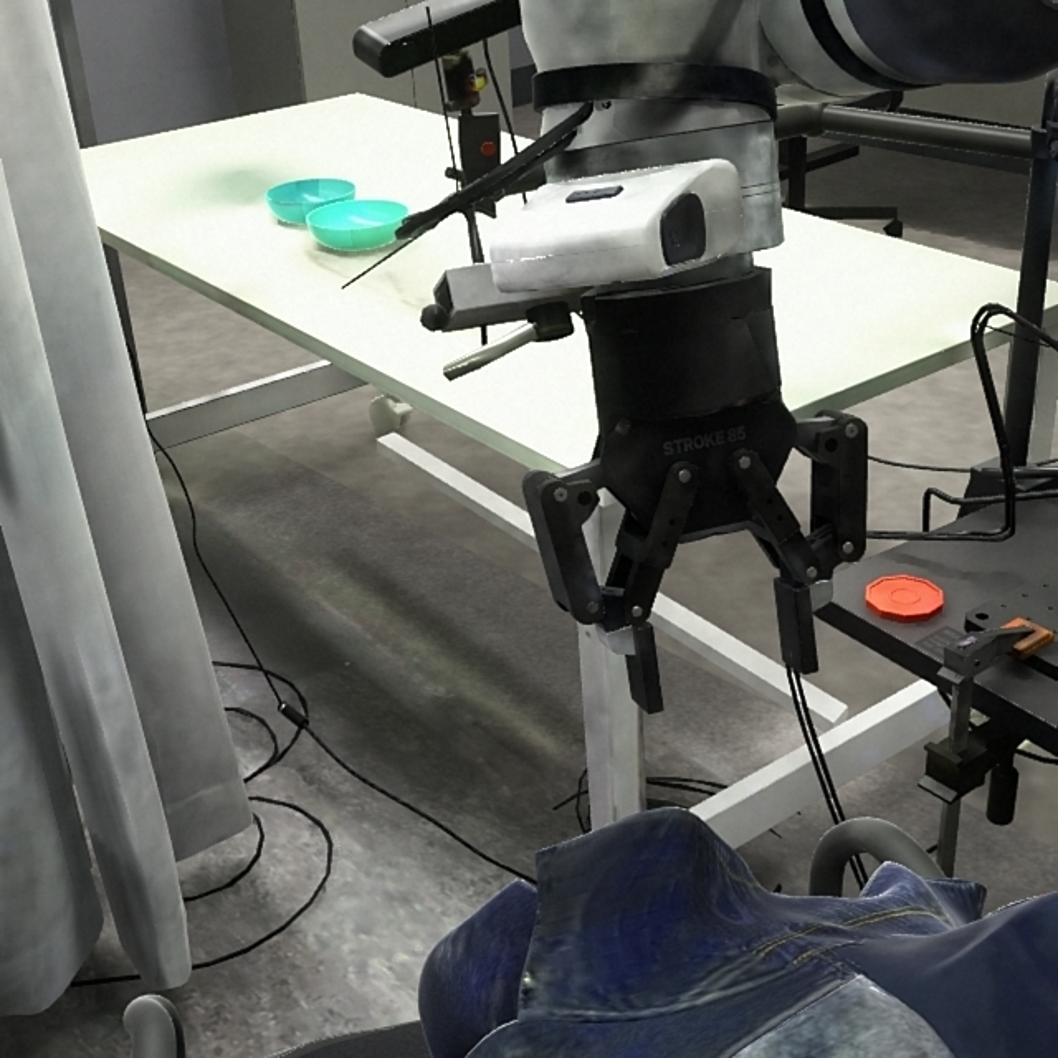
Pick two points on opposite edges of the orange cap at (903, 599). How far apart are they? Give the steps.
Actual size ≈ 6.1 cm
Edges: (866, 599), (941, 599)
Apparent size = 941 - 866 = 75 px
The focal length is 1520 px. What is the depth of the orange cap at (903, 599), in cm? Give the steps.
Depth = focal length · actual size / apparent size = 1520 · 6.1 / 75 = 123.6 cm
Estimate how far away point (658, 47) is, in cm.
53.0
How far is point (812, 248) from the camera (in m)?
2.087
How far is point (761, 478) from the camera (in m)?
0.594
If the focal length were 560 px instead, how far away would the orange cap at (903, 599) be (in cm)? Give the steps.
Depth = focal length · actual size / apparent size = 560 · 6.1 / 75 = 45.5 cm
